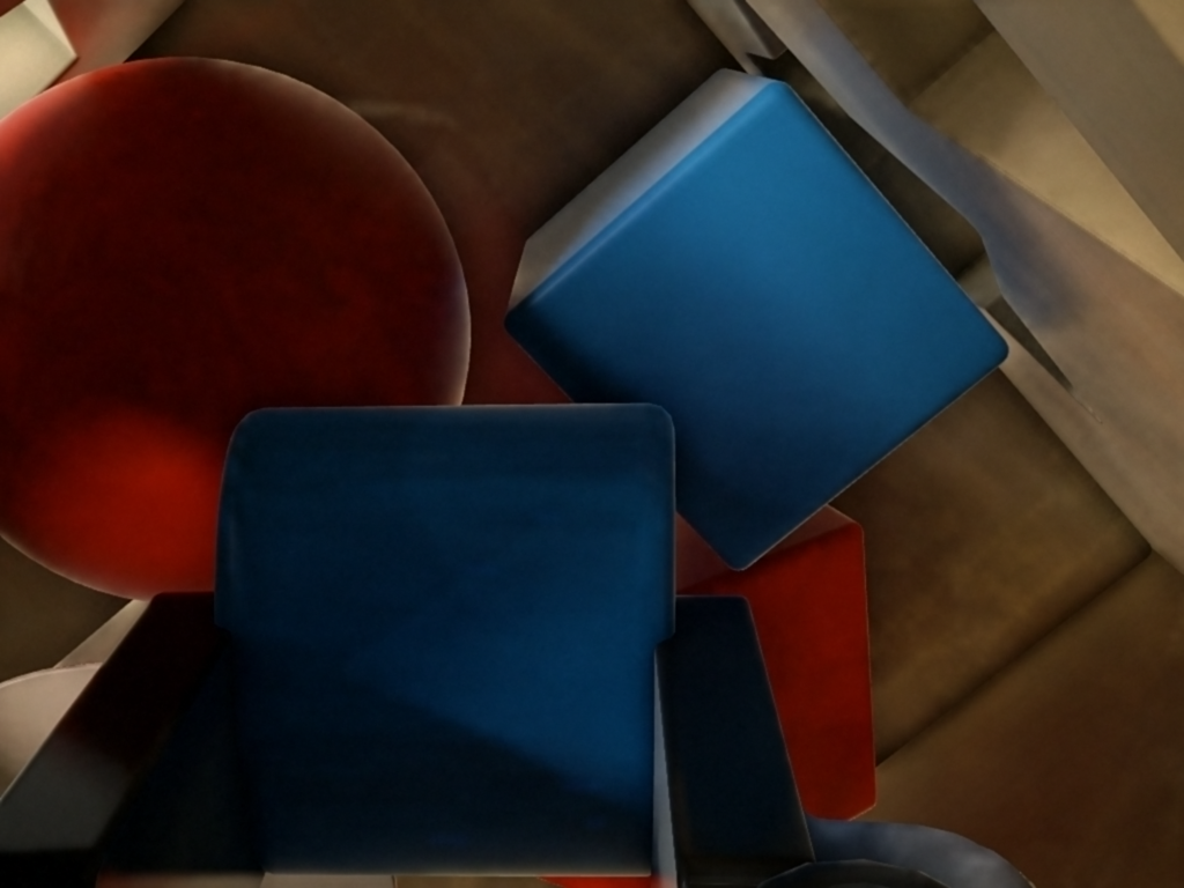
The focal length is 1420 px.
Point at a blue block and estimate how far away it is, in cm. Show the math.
Pixel: (377, 674)
Opposite edges: (444, 406), (444, 875)
Span in pixels = 875 - 406 = 469 px
Actual span ≈ 3.3 cm
Depth = focal length · actual span / span in pixels = 1420 · 3.3 / 469 = 10.0 cm
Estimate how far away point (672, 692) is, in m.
0.086
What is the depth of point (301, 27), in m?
0.154
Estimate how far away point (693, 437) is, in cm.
11.8
